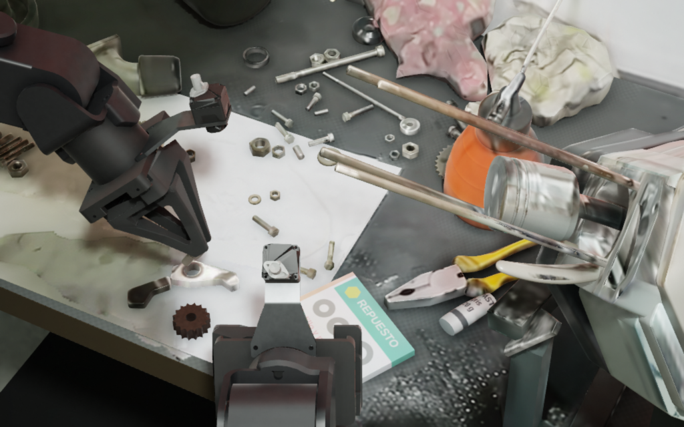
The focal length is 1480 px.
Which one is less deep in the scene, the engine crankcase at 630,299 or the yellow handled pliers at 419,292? the engine crankcase
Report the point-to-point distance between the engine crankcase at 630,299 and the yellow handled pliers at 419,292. roughly 16.1 inches
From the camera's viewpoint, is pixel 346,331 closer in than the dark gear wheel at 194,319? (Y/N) Y
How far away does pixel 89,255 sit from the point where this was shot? roughly 51.8 inches
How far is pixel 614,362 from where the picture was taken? roughly 37.8 inches
